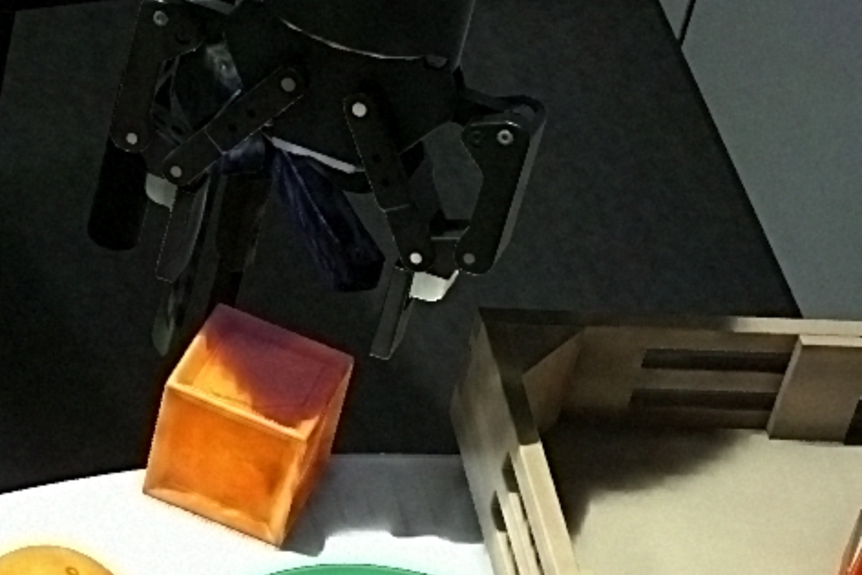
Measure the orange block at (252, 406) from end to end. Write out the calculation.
True span ≈ 7.4 cm
Endpoints: (208, 519), (284, 328)
Apparent span = √((284 − 208)² + (519 − 328)²) = 206 px
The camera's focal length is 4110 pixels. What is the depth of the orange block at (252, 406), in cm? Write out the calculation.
Depth = focal length × true span ÷ apparent span = 4110 × 7.4 ÷ 206 = 147.6 cm
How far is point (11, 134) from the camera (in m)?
2.856
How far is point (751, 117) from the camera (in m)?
2.914
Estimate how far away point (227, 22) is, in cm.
140.2
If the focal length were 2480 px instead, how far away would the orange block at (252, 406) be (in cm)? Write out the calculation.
Depth = focal length × true span ÷ apparent span = 2480 × 7.4 ÷ 206 = 89.1 cm
